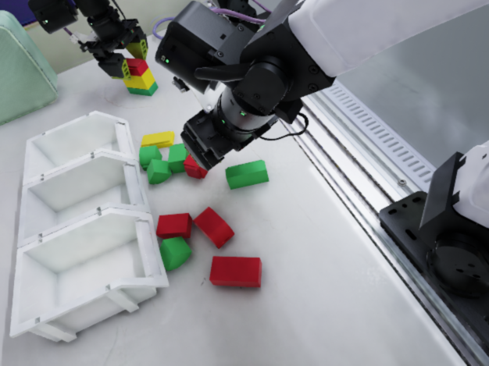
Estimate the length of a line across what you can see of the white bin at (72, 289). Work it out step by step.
Real span: about 13.4 cm
Edges: (60, 230), (100, 320)
Apparent span = sqrt((100 - 60)^2 + (320 - 230)^2) = 98 px
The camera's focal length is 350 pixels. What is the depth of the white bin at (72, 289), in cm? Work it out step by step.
Distance from the camera = focal length * real span / apparent span = 350 * 13.4 / 98 = 47.9 cm
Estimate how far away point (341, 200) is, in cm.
52.1
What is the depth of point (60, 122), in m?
0.81
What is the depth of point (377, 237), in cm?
46.4
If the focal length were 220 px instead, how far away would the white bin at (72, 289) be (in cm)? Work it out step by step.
Distance from the camera = focal length * real span / apparent span = 220 * 13.4 / 98 = 30.1 cm
